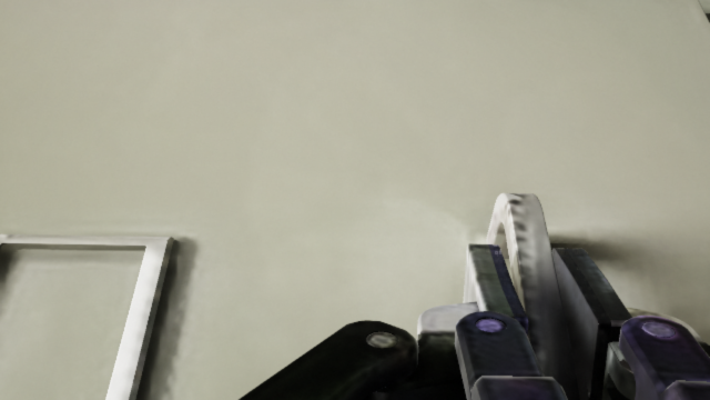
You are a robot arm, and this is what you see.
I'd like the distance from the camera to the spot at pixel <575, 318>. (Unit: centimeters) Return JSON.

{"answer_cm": 14.7}

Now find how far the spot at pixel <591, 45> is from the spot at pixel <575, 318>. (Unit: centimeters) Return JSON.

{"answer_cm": 15.2}

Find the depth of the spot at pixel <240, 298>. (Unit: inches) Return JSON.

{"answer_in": 7.6}

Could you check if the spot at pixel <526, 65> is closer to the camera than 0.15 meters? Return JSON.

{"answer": false}

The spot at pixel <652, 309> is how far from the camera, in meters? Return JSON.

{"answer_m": 0.192}

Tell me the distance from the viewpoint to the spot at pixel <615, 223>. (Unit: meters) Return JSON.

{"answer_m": 0.211}

